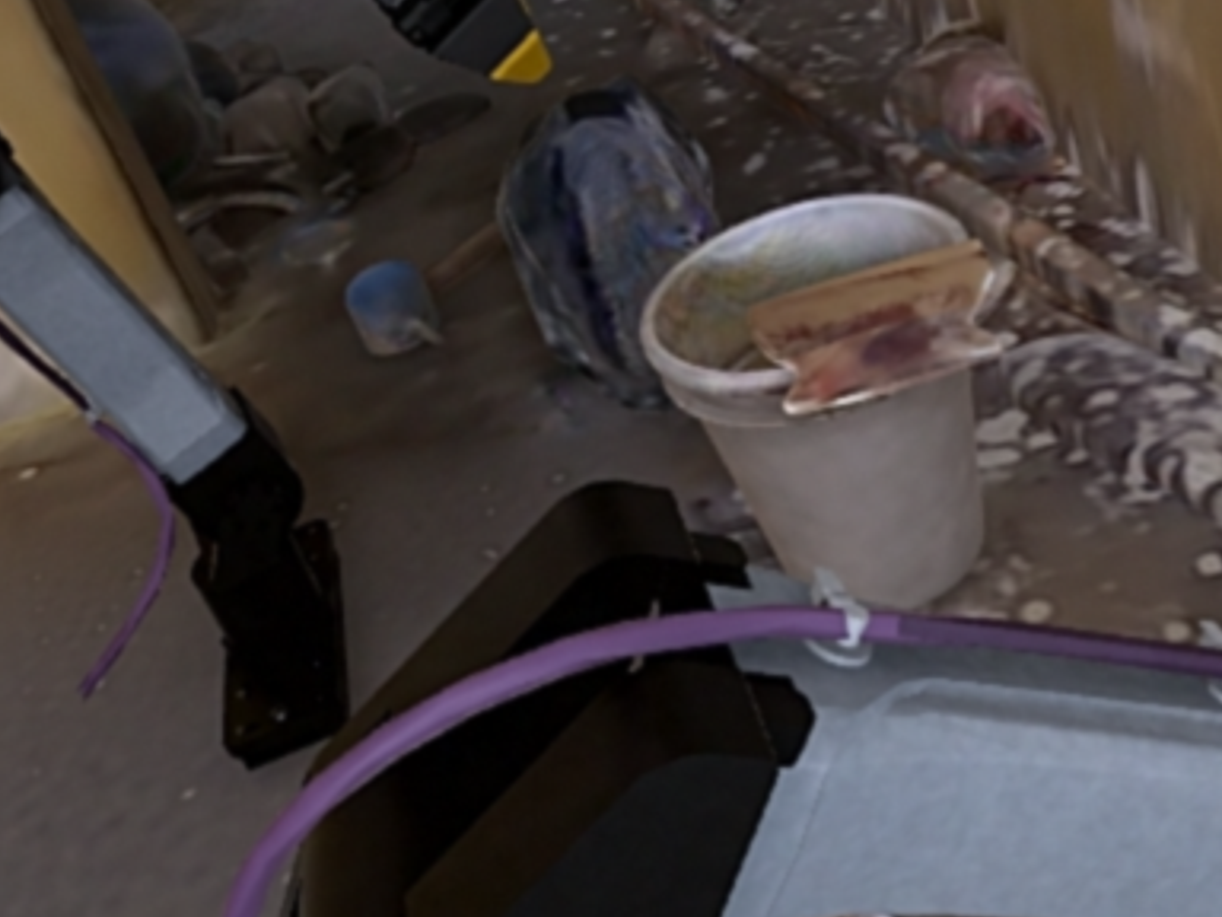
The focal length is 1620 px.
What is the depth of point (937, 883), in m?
0.334
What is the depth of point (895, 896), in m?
0.332
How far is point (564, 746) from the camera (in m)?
0.299
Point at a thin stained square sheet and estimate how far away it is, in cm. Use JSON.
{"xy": [902, 310], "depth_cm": 80.3}
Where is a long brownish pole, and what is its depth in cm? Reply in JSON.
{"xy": [1131, 313], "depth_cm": 104.6}
